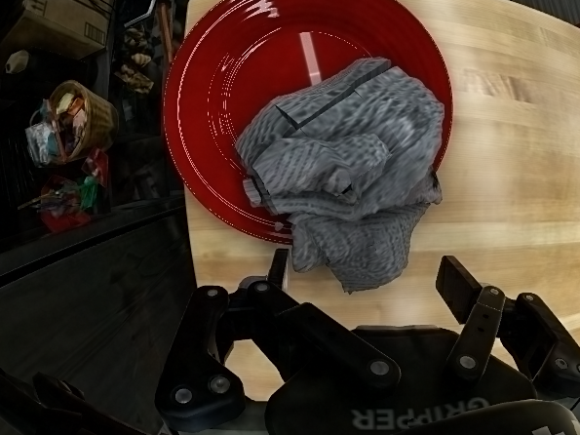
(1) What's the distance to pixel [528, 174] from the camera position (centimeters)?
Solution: 22.7 cm
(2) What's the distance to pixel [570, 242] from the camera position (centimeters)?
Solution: 22.7 cm
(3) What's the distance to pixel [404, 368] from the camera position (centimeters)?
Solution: 7.0 cm
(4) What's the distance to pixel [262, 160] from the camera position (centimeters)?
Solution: 18.7 cm
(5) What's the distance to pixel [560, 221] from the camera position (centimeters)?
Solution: 22.7 cm
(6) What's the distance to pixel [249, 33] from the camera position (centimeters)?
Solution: 23.9 cm
